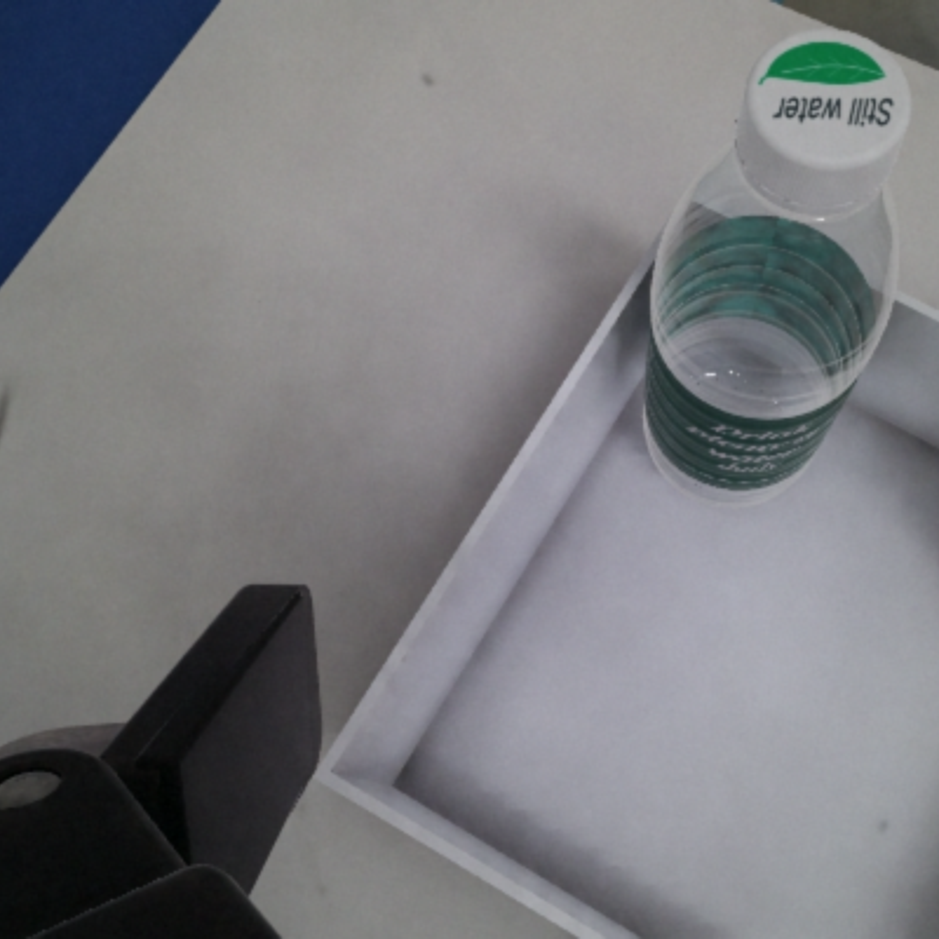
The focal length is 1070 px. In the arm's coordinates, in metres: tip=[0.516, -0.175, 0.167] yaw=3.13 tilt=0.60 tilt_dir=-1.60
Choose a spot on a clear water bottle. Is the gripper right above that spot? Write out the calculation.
Clear water bottle: pixel (738, 301)
Spot straight below the gripper: (641, 740)
Offset right in the image ≈ 0.018 m
Offset up in the image ≈ 0.085 m
Image right, in the arm's axes = (cos(yaw), sin(yaw)) = (cos(3.13), sin(3.13)) = (-1.000, 0.012)
Image up, in the arm's axes = (-sin(yaw), cos(yaw)) = (-0.012, -1.000)
Move = offset right × image right + offset up × image up = 0.018 × (-1.000, 0.012) + 0.085 × (-0.012, -1.000) = (-0.019, -0.085) m
New position = tip + move = (0.516, -0.175) + (-0.019, -0.085) = (0.497, -0.260) m
Length of the move = √((-0.019)² + (-0.085)²) = 0.087 m
Lined up (within 0.02 m)? 0.087 ≥ 0.02, so no
